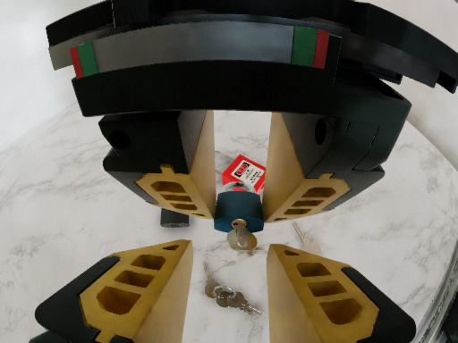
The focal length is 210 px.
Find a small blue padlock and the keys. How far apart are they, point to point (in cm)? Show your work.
Small blue padlock: at (227, 203), depth: about 10.6 cm
Keys: at (242, 231), depth: about 9.2 cm
Offset across the image: about 1.3 cm
Depth offset = 10.6 - 9.2 = 1.4 cm
Straight-line distance = sqrt(offset across the image^2 + depth offset^2) = sqrt(1.3^2 + 1.4^2) = 1.9 cm
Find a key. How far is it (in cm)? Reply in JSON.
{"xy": [306, 243], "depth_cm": 20.1}
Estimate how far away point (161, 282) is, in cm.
5.0
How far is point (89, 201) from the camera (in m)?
0.23
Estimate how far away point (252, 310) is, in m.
0.16
